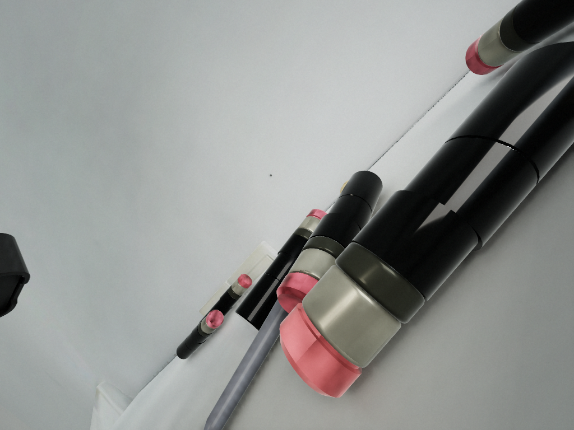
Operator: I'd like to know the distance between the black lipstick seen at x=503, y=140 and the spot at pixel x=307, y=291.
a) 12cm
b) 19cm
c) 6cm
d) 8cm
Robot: c
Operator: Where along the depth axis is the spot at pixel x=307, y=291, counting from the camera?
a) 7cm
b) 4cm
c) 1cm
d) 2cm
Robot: a
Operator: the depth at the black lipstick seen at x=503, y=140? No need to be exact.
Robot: 4cm
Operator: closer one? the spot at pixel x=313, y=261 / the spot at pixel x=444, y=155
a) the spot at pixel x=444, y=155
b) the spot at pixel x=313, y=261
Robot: a
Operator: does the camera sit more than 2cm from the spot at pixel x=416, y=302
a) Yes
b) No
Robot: a
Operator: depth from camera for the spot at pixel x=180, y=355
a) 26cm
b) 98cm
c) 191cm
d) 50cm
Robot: a
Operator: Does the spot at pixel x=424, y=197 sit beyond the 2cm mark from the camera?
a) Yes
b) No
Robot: a
